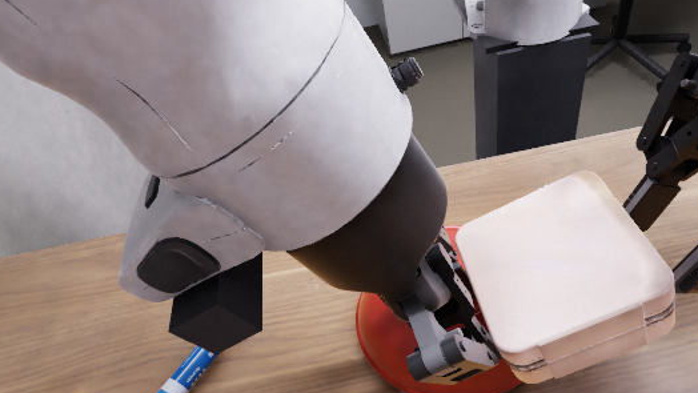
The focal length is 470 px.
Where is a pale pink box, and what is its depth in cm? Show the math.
Position in the image: (549, 272)
Edge pixels: (483, 317), (648, 240)
Apparent size = sqrt((648 - 483)^2 + (317 - 240)^2) = 182 px
Actual size ≈ 9.7 cm
Depth = focal length * actual size / apparent size = 470 * 9.7 / 182 = 25.0 cm
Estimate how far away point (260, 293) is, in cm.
20.7
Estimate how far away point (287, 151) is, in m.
0.139
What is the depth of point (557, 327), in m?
0.248
